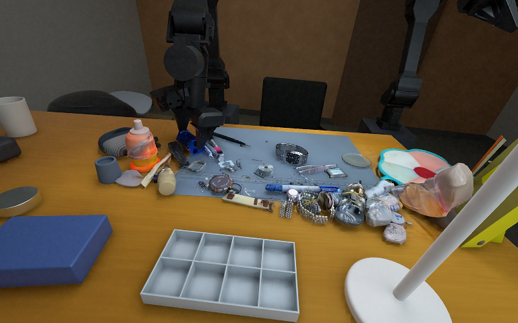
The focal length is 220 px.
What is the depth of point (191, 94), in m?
0.466
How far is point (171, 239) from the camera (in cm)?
30.2
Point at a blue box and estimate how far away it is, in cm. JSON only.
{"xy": [70, 252], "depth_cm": 25.6}
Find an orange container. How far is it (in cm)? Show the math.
Pixel: (144, 161)
Opposite edges: (133, 121), (147, 171)
Size in pixels = sqrt((147 - 133)^2 + (171 - 121)^2) = 52 px
True size ≈ 10.4 cm
Distance = focal length * true size / size in pixels = 220 * 10.4 / 52 = 44.0 cm
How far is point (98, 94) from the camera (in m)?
1.119
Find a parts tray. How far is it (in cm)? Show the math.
Pixel: (204, 274)
Opposite edges: (155, 264), (297, 282)
Size in pixels = sqrt((297 - 155)^2 + (282 - 264)^2) = 143 px
True size ≈ 17.7 cm
Distance = focal length * true size / size in pixels = 220 * 17.7 / 143 = 27.2 cm
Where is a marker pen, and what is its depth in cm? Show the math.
Pixel: (277, 186)
Opposite edges: (265, 188), (340, 190)
Size in pixels = sqrt((340 - 265)^2 + (190 - 188)^2) = 75 px
True size ≈ 14.4 cm
Distance = focal length * true size / size in pixels = 220 * 14.4 / 75 = 42.2 cm
